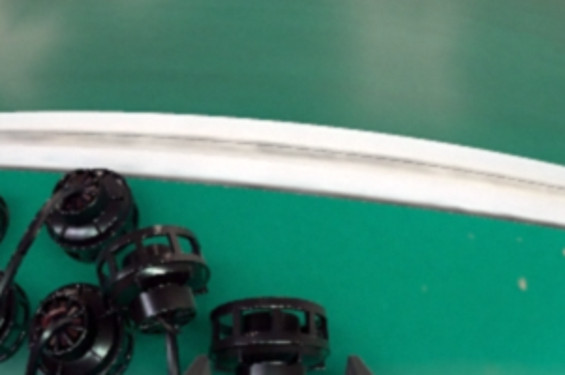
(1) Tell me whether the surface at column 49, row 203 is left or right of the end effector. Format: JSON
Solution: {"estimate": "left"}
(2) Where does the surface at column 44, row 246 sit, left or right, with respect to the gripper? Format: JSON
Solution: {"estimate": "left"}
(3) If we only count the gripper's forward direction, how far is the surface at column 44, row 246 from the fingertips, in centimeters? Format: JSON
Solution: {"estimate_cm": 5}
